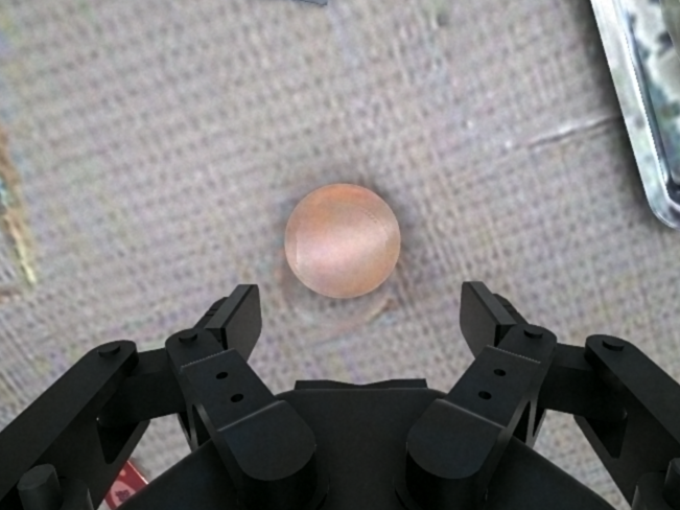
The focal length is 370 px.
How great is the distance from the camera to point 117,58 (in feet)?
0.656

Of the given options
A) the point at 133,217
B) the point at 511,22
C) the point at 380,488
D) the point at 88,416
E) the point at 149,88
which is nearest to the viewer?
the point at 380,488

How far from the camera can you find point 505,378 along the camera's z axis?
0.254ft

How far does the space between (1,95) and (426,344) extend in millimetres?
284

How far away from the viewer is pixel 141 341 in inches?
9.98

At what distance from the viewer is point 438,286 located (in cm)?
23.1

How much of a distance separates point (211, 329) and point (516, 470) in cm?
8.7

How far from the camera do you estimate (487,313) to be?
11.8 centimetres

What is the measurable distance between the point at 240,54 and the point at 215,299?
144mm

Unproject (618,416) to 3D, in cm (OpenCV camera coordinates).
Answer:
(7.3, 4.2, 9.6)

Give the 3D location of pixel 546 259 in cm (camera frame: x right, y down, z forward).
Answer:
(12.6, 0.3, 22.2)

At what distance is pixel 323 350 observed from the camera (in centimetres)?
24.9

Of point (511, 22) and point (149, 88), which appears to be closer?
point (511, 22)

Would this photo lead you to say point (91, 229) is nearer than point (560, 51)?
No

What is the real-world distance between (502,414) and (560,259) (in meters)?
0.188

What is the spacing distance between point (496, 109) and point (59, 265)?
0.276 m

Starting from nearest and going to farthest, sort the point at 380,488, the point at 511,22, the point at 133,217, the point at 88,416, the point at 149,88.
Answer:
1. the point at 380,488
2. the point at 88,416
3. the point at 511,22
4. the point at 149,88
5. the point at 133,217

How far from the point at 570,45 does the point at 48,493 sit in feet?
0.838

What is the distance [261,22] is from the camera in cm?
19.0

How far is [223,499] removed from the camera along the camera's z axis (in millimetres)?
62

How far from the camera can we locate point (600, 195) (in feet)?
0.683

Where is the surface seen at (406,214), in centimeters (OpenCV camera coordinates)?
(4.0, -2.4, 21.8)
